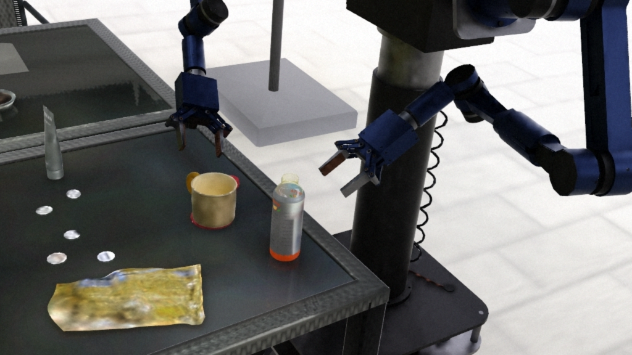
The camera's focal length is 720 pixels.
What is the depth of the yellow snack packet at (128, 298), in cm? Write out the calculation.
Physical size ≈ 25.5 cm
Endpoints: (48, 303), (202, 294)
Size in the image = √((202 - 48)² + (303 - 294)²) = 154 px
Depth = focal length × physical size / size in the image = 720 × 25.5 / 154 = 119.2 cm
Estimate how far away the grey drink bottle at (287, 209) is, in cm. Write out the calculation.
Physical size ≈ 17.3 cm
Endpoints: (284, 261), (290, 173)
Size in the image = √((290 - 284)² + (261 - 173)²) = 88 px
Depth = focal length × physical size / size in the image = 720 × 17.3 / 88 = 141.5 cm
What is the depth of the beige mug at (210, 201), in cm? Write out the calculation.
Physical size ≈ 11.6 cm
Endpoints: (210, 227), (211, 172)
Size in the image = √((211 - 210)² + (227 - 172)²) = 55 px
Depth = focal length × physical size / size in the image = 720 × 11.6 / 55 = 151.9 cm
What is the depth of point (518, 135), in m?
1.221
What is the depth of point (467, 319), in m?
1.827
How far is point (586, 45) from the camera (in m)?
1.149
